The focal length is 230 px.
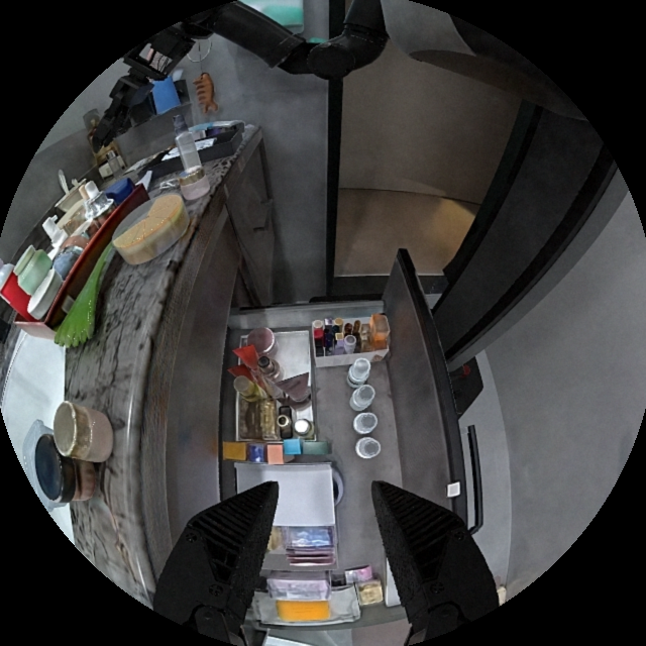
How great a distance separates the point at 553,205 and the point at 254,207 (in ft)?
1.919

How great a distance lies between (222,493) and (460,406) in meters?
0.680

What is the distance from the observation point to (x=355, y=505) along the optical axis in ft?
1.195

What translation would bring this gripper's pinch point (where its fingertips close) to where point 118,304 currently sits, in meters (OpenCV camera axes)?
(-0.179, -0.103, 0.041)

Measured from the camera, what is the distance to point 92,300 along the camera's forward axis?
12.5 centimetres

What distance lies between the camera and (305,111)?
0.419m

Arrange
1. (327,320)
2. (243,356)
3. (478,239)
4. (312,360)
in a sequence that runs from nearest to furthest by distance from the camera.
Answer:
(478,239) → (243,356) → (327,320) → (312,360)

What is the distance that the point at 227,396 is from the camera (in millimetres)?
480

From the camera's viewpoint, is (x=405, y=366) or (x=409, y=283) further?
(x=405, y=366)

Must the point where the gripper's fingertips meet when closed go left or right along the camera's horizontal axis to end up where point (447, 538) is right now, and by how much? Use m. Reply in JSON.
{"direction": "right", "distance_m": 0.044}

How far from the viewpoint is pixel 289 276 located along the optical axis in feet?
3.291

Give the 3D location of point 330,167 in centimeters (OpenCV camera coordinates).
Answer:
(2.2, -45.8, 56.9)

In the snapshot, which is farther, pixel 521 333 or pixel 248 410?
pixel 521 333

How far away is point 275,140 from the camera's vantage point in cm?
48.8

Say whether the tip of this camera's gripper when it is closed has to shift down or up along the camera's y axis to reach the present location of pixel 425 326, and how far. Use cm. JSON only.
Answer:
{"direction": "up", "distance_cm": 8.2}

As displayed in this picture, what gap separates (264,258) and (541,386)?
115.1 cm

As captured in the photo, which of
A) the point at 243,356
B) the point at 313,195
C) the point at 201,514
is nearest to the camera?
the point at 201,514

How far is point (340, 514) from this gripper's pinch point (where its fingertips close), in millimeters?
394

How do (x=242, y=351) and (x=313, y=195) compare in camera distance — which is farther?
(x=313, y=195)

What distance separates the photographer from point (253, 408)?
0.410m

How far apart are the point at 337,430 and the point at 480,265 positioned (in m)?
0.430

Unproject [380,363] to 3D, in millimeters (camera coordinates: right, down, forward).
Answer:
(134, 96, 522)

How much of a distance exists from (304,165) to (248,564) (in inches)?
29.90

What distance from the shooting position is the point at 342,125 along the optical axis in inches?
49.71

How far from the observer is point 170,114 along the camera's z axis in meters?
0.338

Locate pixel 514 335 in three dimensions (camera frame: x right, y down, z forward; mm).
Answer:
(879, 58, 801)

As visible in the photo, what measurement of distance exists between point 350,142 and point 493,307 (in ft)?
5.707
